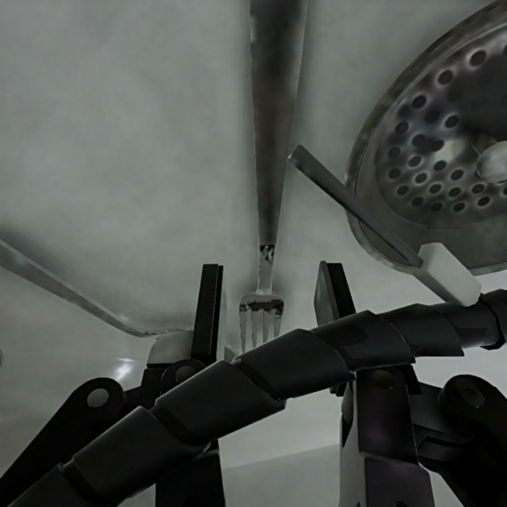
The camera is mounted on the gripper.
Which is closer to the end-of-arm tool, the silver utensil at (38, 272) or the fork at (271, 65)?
fork
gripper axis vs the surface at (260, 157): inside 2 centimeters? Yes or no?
no
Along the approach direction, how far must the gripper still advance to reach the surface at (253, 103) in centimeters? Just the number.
1.8
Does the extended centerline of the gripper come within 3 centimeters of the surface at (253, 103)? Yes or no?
no
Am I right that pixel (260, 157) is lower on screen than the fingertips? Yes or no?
no
